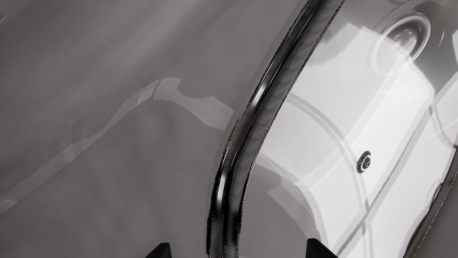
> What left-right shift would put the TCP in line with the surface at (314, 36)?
2.5 centimeters right
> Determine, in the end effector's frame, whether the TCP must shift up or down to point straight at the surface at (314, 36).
up
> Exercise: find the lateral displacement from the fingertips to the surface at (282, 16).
2.8 centimeters right
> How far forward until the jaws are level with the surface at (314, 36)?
~1.8 centimeters
